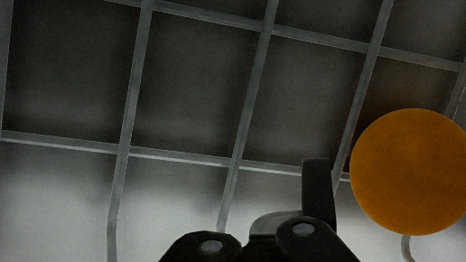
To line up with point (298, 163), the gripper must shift left.
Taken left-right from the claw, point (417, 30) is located 0.5cm to the right.
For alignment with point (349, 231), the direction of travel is left.
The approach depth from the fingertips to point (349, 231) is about 3.9cm.
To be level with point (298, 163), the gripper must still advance 3.0cm.
